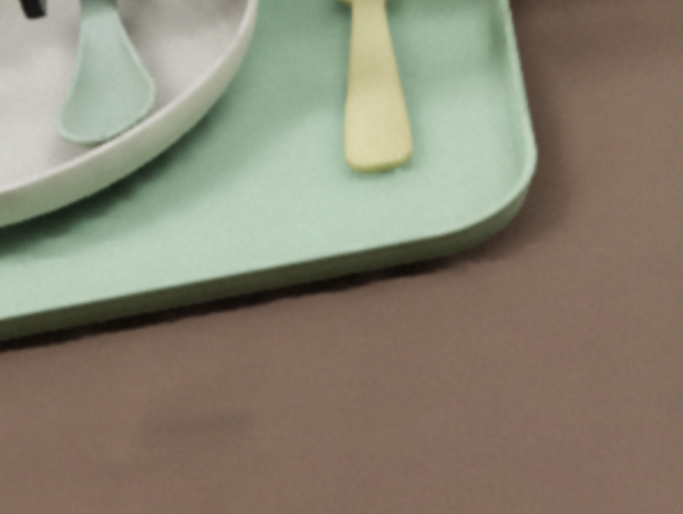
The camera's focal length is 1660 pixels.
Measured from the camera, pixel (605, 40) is 58 cm away.
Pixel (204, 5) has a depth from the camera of 64 cm.
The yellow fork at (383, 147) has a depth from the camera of 54 cm.
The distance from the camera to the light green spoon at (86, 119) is 59 cm.
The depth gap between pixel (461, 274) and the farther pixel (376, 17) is 10 cm.
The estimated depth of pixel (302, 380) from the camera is 48 cm.
